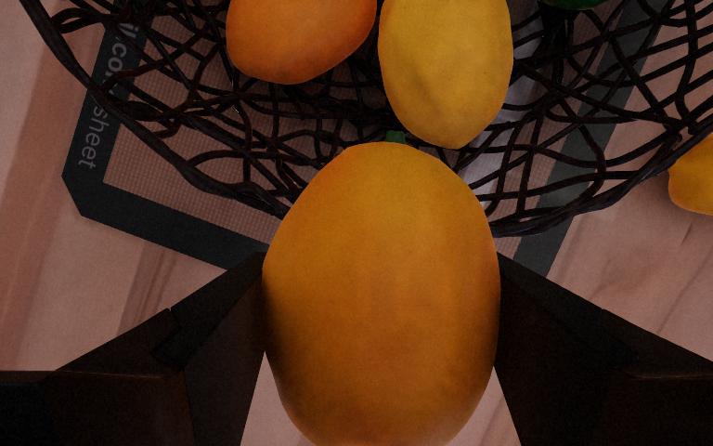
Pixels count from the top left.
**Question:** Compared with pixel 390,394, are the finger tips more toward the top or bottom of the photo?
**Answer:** Top

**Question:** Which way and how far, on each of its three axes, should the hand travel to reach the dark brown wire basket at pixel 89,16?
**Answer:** Left: 106mm, up: 58mm, forward: 100mm

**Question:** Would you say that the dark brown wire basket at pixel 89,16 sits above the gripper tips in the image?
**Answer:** Yes

